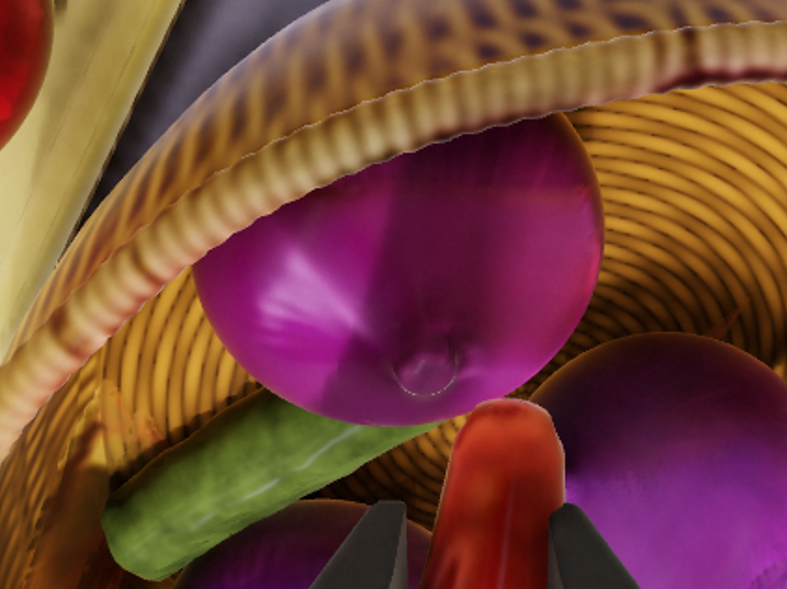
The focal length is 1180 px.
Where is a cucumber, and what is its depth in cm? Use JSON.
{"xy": [224, 465], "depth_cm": 25.2}
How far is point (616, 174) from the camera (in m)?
0.246
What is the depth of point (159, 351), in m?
0.253
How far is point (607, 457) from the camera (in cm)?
22.6
